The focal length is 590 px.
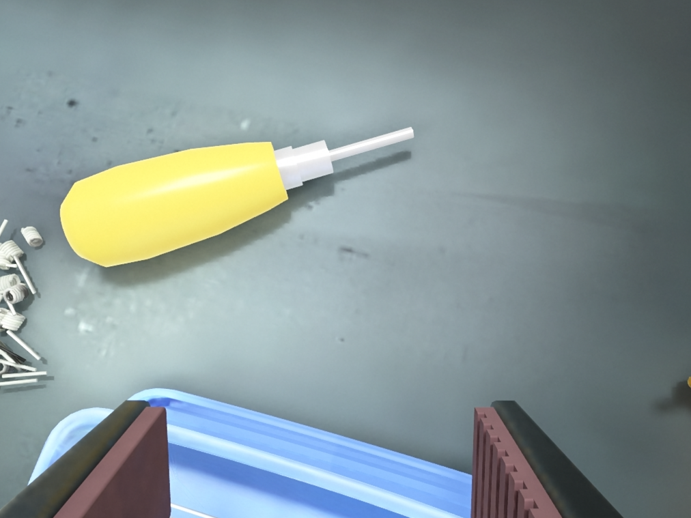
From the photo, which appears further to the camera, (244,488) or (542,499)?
(244,488)

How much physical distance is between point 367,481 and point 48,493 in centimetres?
9.5

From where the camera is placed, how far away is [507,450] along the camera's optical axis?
0.080 metres

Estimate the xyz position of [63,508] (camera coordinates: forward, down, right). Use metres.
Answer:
(0.066, 0.028, -0.032)

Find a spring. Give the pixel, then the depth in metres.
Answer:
[4, 255], 0.168 metres

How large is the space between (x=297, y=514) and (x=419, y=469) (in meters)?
0.032

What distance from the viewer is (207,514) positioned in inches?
5.80

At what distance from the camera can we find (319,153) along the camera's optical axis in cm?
15.6

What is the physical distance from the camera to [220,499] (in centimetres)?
14.8

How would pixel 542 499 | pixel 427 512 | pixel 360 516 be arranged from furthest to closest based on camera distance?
pixel 360 516
pixel 427 512
pixel 542 499

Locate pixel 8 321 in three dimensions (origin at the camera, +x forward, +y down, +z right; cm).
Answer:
(16.4, 1.7, -9.4)

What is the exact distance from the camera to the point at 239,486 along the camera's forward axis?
14.8cm

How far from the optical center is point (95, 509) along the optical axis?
0.068m

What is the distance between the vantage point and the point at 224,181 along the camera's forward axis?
149mm

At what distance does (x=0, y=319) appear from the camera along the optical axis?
6.46 inches

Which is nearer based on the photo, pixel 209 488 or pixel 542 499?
pixel 542 499
